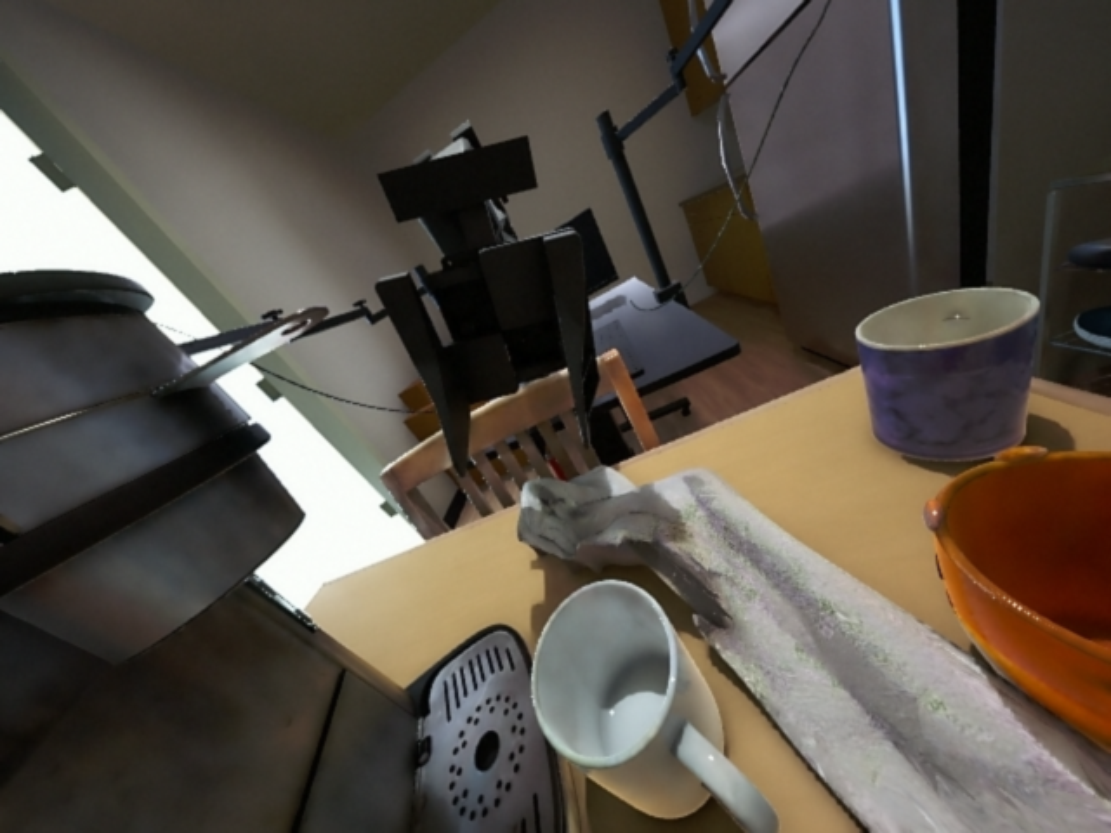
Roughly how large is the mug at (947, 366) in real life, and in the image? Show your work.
Physical size ≈ 12.0 cm
Edges: (947, 291), (947, 461)
Size in the image = 461 - 291 = 170 px
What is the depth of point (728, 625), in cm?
19.5
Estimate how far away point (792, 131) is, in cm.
104.0
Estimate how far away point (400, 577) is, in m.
0.454
